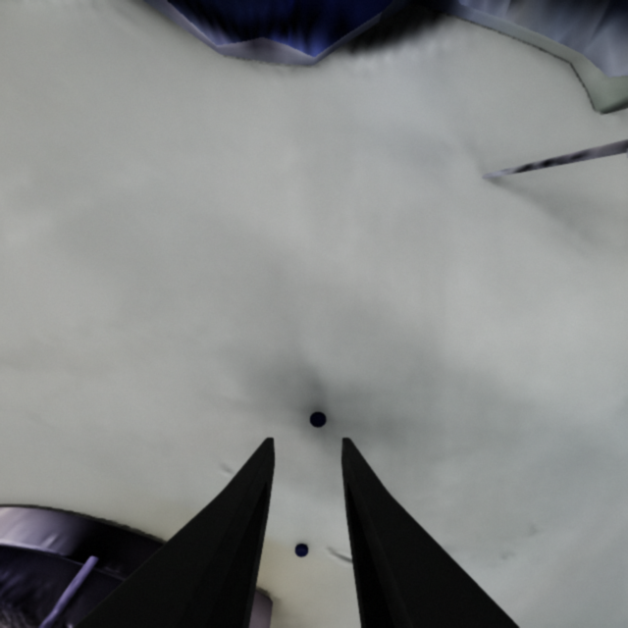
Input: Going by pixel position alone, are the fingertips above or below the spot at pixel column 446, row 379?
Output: below
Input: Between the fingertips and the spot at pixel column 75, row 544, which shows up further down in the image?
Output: the spot at pixel column 75, row 544
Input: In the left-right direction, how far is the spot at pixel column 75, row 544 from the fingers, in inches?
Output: left: 5.3 inches
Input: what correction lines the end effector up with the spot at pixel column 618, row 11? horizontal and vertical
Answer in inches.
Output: right: 3.7 inches / up: 6.0 inches
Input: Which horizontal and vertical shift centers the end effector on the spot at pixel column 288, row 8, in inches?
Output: left: 0.2 inches / up: 6.0 inches
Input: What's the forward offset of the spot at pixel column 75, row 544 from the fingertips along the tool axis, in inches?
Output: 0.3 inches
